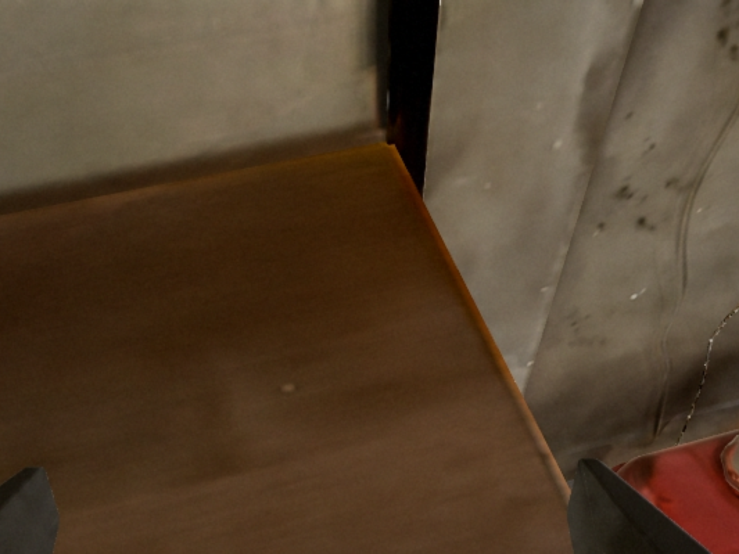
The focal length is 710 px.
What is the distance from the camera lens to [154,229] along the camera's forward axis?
445 millimetres

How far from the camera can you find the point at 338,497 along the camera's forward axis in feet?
1.086

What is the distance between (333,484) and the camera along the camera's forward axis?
1.101 feet

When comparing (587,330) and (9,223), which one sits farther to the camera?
(587,330)

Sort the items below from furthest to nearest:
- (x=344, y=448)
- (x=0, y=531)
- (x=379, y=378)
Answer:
(x=379, y=378) → (x=344, y=448) → (x=0, y=531)

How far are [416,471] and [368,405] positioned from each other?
0.140 ft

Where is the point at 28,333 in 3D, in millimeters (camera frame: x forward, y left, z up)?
(393, 191, -31)

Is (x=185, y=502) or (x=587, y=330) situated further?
(x=587, y=330)

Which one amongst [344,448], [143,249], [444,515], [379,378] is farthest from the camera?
[143,249]

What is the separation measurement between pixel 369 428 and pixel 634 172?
1.329ft

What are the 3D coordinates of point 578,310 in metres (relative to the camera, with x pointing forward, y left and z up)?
(0.796, -0.231, -0.037)

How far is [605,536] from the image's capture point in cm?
10.7

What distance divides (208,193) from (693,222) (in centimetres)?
50.3

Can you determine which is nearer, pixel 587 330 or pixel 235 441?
pixel 235 441

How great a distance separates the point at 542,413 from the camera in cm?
97.8

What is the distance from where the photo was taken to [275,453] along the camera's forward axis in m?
0.346

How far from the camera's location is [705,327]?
0.915m

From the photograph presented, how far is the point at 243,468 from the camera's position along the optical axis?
340 mm

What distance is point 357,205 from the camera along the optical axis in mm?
458

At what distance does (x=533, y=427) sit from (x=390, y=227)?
0.154 m

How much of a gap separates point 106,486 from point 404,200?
0.804 feet

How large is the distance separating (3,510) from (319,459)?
0.813ft

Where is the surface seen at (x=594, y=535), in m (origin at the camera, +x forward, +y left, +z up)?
(0.112, -0.035, -0.040)
